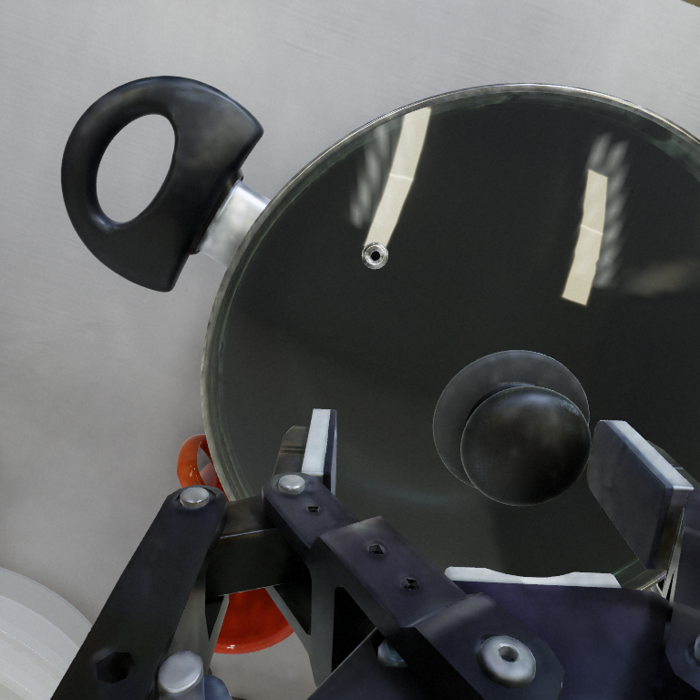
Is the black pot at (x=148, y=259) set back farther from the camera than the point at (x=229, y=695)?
Yes

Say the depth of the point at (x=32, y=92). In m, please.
Around 0.302 m

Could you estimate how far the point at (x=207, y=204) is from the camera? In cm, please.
Around 21.9 cm

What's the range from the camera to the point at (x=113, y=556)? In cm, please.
Around 39.3 cm

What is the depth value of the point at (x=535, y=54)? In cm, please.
Around 29.9 cm

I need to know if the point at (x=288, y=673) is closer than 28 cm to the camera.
No

